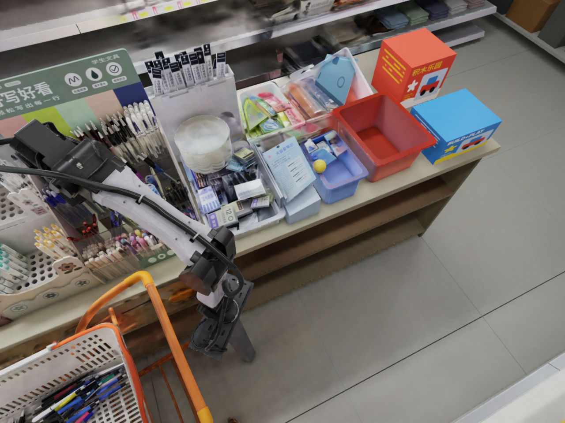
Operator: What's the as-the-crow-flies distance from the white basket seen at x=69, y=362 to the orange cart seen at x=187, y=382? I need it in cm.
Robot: Approximately 40.9 centimeters
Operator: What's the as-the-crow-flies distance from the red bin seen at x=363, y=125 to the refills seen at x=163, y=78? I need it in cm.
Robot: Approximately 73.0 centimeters
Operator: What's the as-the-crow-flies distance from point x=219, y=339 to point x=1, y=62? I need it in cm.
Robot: Approximately 212.2 centimeters
